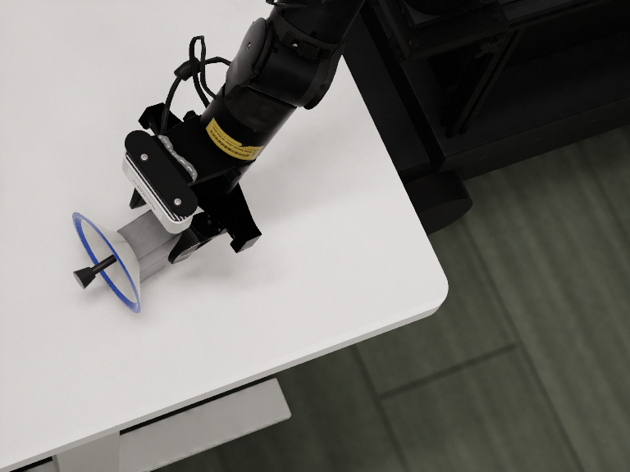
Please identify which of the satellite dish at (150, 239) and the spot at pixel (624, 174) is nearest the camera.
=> The satellite dish at (150, 239)
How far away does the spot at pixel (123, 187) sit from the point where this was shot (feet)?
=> 3.9ft
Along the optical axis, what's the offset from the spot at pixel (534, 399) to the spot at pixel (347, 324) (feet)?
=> -2.6ft
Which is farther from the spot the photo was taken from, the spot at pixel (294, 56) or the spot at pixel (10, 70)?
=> The spot at pixel (10, 70)
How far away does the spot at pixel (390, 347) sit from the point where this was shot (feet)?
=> 6.5ft
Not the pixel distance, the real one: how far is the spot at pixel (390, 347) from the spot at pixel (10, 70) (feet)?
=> 3.0ft
